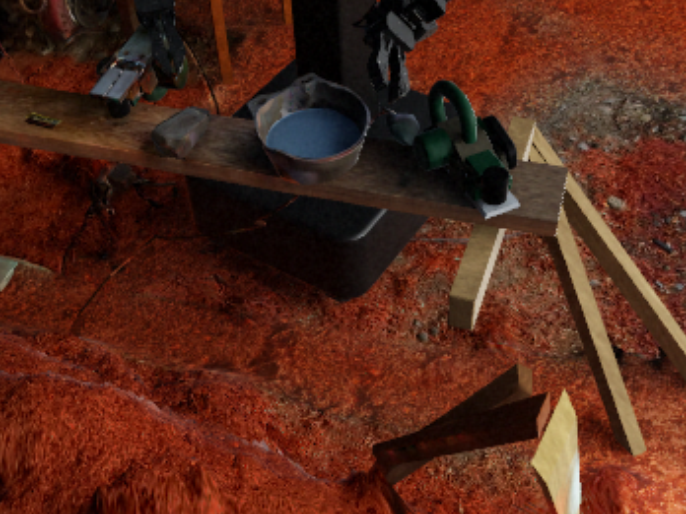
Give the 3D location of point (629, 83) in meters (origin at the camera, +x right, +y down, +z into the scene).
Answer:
(0.942, -0.570, 3.481)

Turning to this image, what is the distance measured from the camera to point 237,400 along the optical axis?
2.494 meters

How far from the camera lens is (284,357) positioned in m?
2.759

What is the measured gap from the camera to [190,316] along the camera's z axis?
286.1 centimetres

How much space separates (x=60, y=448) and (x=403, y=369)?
0.995 m

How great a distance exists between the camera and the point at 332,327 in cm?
283.3

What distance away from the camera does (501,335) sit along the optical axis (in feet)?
8.944

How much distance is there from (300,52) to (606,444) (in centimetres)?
122.9

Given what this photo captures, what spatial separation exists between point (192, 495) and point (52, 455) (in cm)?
28.1

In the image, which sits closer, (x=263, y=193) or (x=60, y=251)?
(x=263, y=193)

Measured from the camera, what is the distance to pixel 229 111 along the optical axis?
11.374 feet

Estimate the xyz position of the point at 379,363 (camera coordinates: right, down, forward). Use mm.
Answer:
(94, 277, 2734)

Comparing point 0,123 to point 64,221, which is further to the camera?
point 64,221

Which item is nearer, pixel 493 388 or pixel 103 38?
pixel 493 388

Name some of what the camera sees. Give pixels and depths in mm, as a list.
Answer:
- grey stone block [178, 128]: 2206 mm
- planer [464, 136]: 2069 mm
- large round basin [326, 127]: 2195 mm

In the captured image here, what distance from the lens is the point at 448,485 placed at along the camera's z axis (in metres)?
2.477

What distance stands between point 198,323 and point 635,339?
3.800ft

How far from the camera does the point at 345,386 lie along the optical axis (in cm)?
268.6
